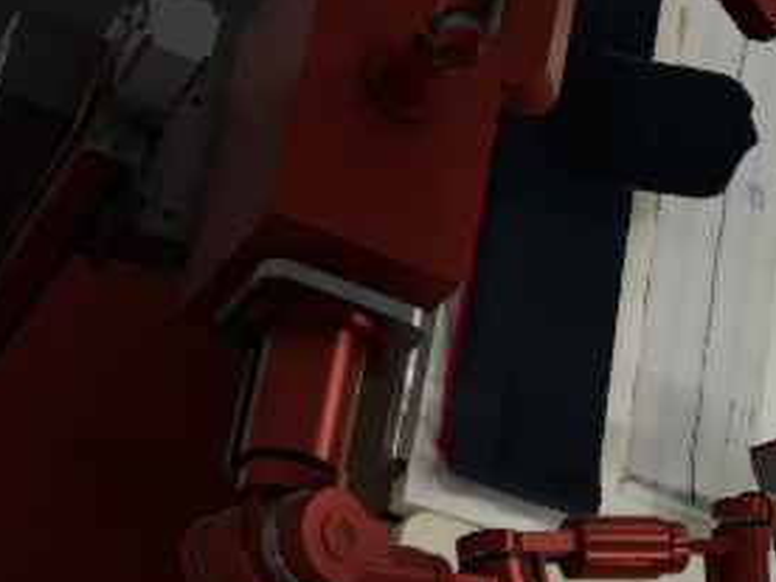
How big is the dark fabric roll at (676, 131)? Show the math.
Physical size ≈ 21.0 cm
Edges: (557, 110), (755, 146)
Apparent size = √((755 - 557)² + (146 - 110)²) = 201 px
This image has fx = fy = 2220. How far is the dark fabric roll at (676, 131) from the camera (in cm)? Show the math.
Depth = focal length × physical size / apparent size = 2220 × 21.0 / 201 = 231.9 cm
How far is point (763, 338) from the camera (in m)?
2.427
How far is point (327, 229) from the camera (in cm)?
171.3
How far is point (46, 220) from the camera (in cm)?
194.5
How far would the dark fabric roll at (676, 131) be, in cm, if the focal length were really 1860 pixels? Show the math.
Depth = focal length × physical size / apparent size = 1860 × 21.0 / 201 = 194.3 cm
